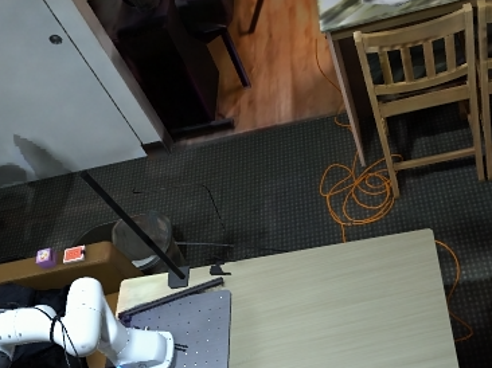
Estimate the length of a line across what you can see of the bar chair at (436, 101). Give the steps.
True span ≈ 46.0 cm
Endpoints: (375, 117), (476, 92)
Span in the image = √((476 - 375)² + (117 - 92)²) = 104 px
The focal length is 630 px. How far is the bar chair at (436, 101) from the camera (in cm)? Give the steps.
Distance = focal length × true span / span in the image = 630 × 46.0 / 104 = 278.7 cm
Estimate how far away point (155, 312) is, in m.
2.35
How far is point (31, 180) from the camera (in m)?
4.21
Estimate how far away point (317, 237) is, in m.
3.29
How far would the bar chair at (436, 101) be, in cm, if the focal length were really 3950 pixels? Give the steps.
Distance = focal length × true span / span in the image = 3950 × 46.0 / 104 = 1747.1 cm
